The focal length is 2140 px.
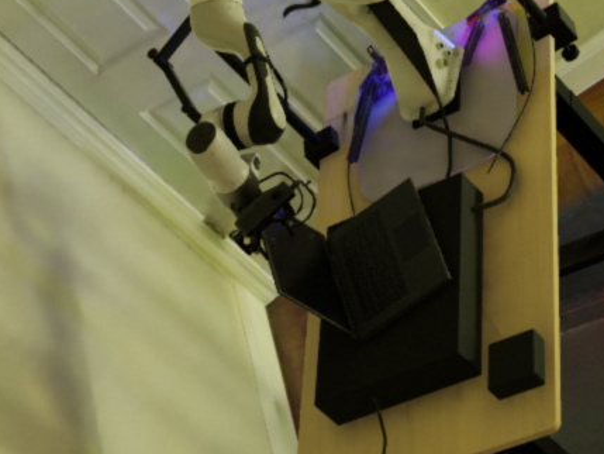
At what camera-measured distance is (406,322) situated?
4409 mm

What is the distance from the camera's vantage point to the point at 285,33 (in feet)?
18.275

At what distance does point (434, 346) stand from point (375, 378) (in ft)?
0.478

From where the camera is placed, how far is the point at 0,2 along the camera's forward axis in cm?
545.1

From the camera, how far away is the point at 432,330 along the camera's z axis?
14.260ft

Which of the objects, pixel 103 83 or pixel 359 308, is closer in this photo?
pixel 359 308

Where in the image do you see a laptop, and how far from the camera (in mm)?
(386,264), 4523 mm

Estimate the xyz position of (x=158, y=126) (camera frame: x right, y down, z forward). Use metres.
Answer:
(-0.389, -0.273, 5.800)

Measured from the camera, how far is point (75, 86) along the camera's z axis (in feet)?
18.614

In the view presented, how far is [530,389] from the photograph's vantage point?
4.210 meters

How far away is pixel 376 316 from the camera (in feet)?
14.602

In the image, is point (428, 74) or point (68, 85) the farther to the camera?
point (68, 85)

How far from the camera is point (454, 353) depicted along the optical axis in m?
4.272

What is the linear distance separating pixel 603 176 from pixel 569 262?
352 millimetres

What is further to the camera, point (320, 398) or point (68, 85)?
point (68, 85)

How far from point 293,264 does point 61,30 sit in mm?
1367

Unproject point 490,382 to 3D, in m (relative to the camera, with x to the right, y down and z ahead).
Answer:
(0.371, 0.306, 4.224)

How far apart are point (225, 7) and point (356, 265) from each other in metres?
0.635
